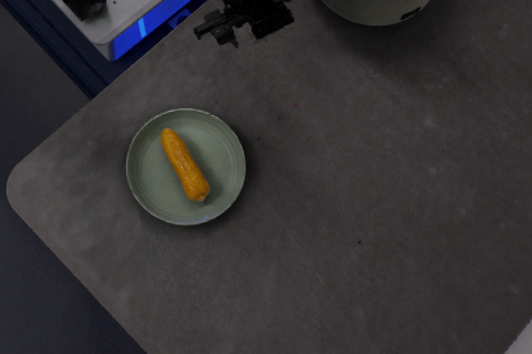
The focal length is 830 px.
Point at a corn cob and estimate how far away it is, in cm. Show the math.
Position in the image: (174, 155)
Edges: (165, 128), (202, 200)
Apparent size = √((202 - 165)² + (200 - 128)²) = 81 px
True size ≈ 13.2 cm
Distance = focal length × true size / apparent size = 830 × 13.2 / 81 = 135.3 cm
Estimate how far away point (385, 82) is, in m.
1.471
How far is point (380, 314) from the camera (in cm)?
133.1
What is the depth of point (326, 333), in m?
1.310
